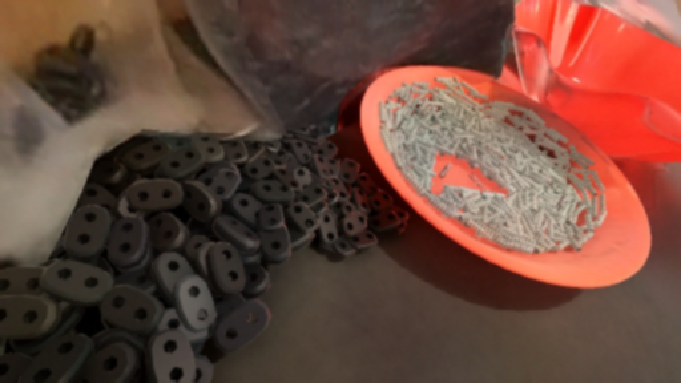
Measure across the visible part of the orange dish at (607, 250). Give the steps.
Physical size ≈ 19.1 cm
Edge pixels: (369, 87), (640, 267)
Size in pixels = sqrt((640 - 369)^2 + (267 - 87)^2) = 325 px
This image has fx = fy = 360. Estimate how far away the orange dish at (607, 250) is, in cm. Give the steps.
Depth = focal length * physical size / size in pixels = 360 * 19.1 / 325 = 21.2 cm
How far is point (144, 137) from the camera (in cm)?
18.2
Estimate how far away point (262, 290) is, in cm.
15.1
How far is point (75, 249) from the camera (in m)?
0.134
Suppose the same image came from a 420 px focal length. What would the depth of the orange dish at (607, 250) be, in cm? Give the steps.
Depth = focal length * physical size / size in pixels = 420 * 19.1 / 325 = 24.7 cm
